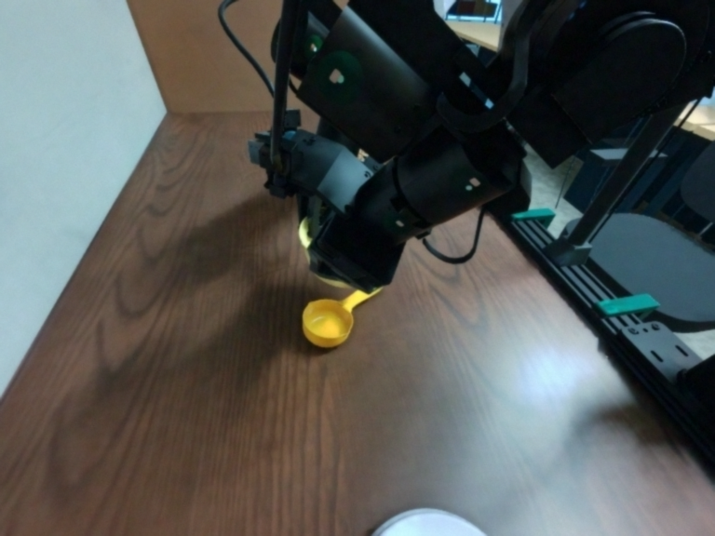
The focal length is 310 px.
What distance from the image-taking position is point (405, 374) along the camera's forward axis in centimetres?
38.5

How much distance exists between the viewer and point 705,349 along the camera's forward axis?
1.340 m

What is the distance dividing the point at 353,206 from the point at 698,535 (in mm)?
438

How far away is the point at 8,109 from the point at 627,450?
2.733 ft

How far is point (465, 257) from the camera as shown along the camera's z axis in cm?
25.0

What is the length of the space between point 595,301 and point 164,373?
59.8cm

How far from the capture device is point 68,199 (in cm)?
47.9

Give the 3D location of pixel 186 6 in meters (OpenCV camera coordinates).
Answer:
(-0.433, -0.661, 0.788)

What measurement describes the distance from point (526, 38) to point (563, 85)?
0.082 ft

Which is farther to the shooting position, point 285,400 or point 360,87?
point 285,400

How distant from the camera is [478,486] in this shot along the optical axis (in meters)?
0.306

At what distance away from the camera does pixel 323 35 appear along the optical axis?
0.953 ft

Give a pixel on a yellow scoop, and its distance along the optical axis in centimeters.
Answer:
[333, 319], 43.4 centimeters

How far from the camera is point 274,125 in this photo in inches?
5.80

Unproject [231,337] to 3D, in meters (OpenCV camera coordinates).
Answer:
(-0.165, 0.091, 0.408)

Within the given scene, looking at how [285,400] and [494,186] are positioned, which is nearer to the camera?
[494,186]

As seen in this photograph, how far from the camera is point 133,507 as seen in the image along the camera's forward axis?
0.914 ft

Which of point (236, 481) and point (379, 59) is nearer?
point (379, 59)
